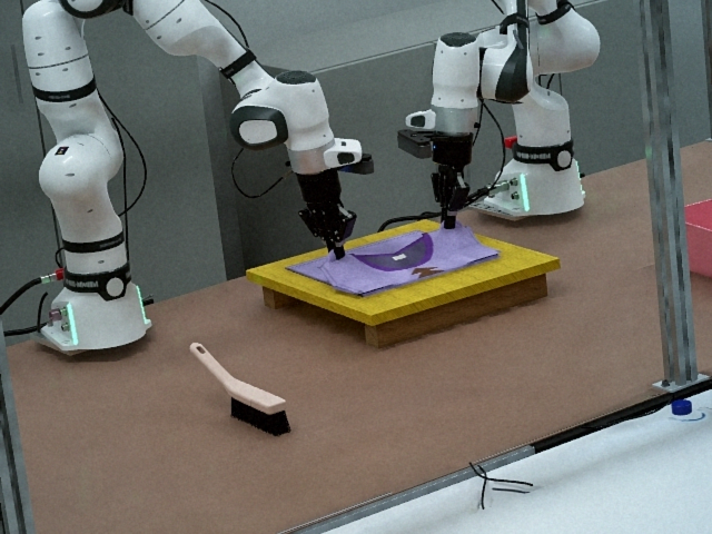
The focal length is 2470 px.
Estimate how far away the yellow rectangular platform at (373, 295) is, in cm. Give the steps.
Actual size ≈ 54.3 cm
Edges: (266, 305), (545, 280)
Size in the image = sqrt((545 - 266)^2 + (305 - 280)^2) = 280 px
Distance = focal length * actual size / size in the image = 2470 * 54.3 / 280 = 479.0 cm
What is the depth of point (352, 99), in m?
6.329
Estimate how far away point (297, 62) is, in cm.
638.4
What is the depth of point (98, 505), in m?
3.834
